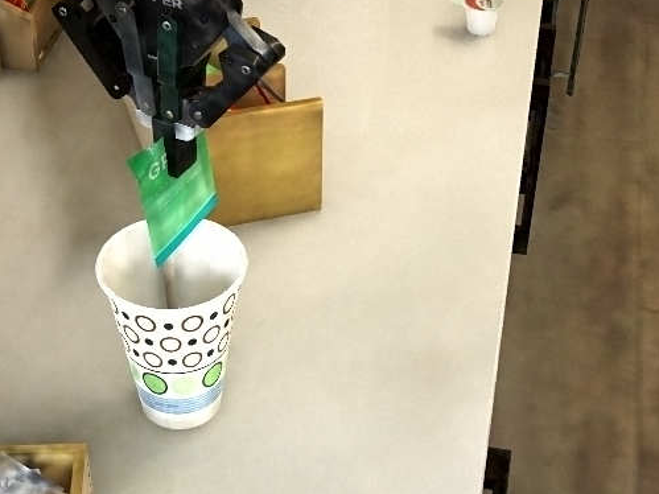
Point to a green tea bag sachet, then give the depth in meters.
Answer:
[190, 192], 0.784 meters

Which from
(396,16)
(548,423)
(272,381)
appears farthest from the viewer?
(548,423)

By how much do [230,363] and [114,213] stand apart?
182 millimetres

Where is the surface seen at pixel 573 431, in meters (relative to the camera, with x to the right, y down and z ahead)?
(0.359, 0.271, 2.040)

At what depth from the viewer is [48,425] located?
859mm

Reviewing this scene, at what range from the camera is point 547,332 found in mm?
2205

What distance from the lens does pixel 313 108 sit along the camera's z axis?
0.969m

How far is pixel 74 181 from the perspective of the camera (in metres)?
1.052

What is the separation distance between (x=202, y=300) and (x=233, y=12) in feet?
0.756

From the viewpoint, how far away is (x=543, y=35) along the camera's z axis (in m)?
1.435

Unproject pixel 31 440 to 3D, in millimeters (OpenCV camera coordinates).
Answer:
(-182, 118, 849)

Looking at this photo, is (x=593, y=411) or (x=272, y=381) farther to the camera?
(x=593, y=411)

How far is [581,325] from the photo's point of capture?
2.218 m

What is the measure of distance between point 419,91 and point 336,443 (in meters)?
0.400

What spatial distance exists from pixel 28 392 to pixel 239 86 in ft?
0.963

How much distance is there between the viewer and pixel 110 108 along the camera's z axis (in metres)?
1.128

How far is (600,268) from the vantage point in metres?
2.328

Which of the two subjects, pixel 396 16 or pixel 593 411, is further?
pixel 593 411
